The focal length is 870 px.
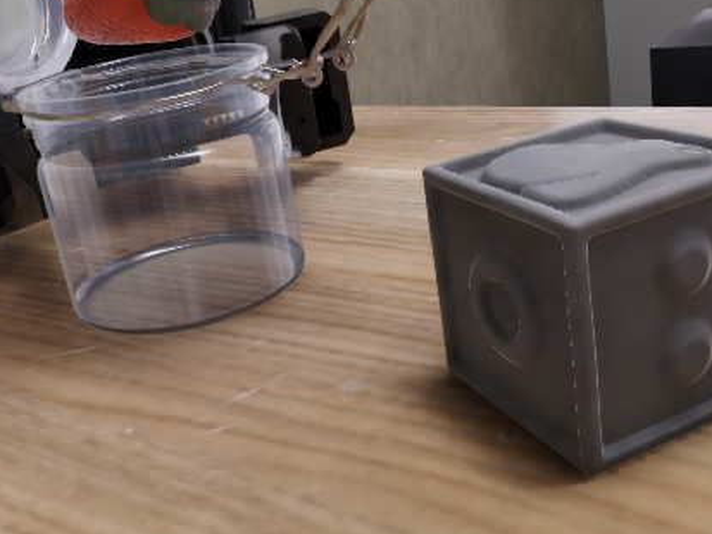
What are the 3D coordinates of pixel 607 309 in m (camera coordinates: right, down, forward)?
(0.048, 0.008, 0.171)

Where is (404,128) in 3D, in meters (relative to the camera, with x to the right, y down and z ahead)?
(0.025, -0.074, 0.457)

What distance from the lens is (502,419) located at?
203 mm

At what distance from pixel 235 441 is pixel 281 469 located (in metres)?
0.02

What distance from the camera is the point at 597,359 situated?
0.569 ft

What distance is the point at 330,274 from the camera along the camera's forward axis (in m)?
0.29

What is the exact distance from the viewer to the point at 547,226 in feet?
0.54

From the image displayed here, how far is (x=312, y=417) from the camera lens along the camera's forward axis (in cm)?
21.4

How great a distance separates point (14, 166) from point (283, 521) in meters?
0.18

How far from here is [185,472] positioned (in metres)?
0.20

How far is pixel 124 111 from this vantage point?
0.785 ft

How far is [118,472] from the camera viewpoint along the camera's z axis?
204mm
